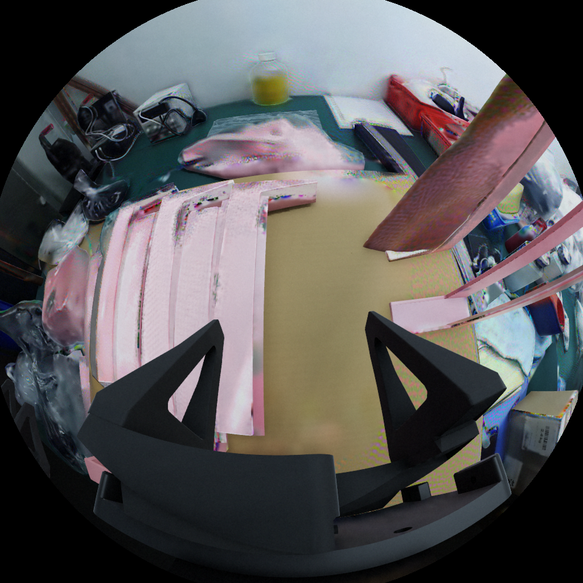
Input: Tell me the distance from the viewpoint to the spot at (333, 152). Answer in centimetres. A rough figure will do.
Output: approx. 37 centimeters
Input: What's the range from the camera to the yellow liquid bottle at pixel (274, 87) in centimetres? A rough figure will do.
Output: approx. 48 centimeters
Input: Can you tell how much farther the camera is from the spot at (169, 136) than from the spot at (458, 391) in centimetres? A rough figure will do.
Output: approx. 46 centimeters
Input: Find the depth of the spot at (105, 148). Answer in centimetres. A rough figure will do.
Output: approx. 46 centimeters
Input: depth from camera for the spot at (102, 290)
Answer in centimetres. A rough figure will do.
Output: approx. 20 centimeters
